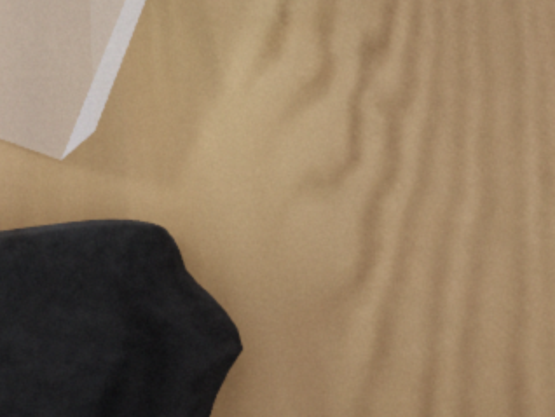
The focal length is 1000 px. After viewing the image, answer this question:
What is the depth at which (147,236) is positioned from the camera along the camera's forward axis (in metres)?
0.264

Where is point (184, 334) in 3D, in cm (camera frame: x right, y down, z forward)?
(-2.3, 3.1, 24.7)

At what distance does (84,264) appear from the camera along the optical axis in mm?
259

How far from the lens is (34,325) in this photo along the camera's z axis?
0.813 feet

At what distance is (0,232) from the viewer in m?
0.267

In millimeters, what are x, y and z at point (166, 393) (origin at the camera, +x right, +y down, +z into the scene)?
(-27, 44, 237)

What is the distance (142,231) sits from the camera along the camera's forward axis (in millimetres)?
265

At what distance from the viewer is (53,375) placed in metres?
0.240

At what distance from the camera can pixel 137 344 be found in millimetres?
245

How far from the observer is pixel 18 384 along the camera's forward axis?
238 mm

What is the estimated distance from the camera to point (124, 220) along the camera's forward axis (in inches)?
10.57
